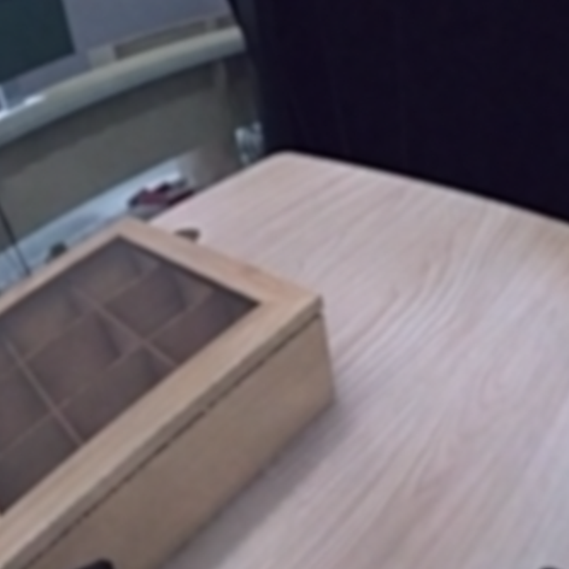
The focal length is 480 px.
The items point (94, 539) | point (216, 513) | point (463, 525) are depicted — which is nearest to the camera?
point (94, 539)

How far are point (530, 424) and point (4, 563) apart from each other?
30.7 centimetres

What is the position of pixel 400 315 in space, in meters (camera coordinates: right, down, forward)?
(0.094, 0.025, 0.380)

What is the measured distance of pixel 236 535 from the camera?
0.816ft

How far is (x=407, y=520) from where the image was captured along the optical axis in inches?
9.34

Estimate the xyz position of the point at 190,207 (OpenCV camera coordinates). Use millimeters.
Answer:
(-125, -102, 624)

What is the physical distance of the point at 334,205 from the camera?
557mm

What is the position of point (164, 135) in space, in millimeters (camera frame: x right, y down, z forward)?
(-476, -587, 1798)

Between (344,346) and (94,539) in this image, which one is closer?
(94,539)

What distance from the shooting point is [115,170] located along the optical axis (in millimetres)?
1703

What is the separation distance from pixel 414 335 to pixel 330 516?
0.530 feet

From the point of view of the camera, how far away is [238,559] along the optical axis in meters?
0.236

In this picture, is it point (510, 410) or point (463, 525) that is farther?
point (510, 410)

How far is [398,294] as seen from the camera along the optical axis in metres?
0.402

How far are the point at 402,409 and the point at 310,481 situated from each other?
7.9cm

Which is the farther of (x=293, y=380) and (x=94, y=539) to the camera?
(x=293, y=380)

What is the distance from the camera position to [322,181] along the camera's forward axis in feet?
2.032

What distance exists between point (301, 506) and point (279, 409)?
60mm

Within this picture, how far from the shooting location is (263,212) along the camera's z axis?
22.51 inches

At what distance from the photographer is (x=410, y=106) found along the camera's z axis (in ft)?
4.648

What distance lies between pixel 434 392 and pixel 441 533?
0.106 metres

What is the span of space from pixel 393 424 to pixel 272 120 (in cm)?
146.8

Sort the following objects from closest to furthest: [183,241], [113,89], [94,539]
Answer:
1. [94,539]
2. [183,241]
3. [113,89]
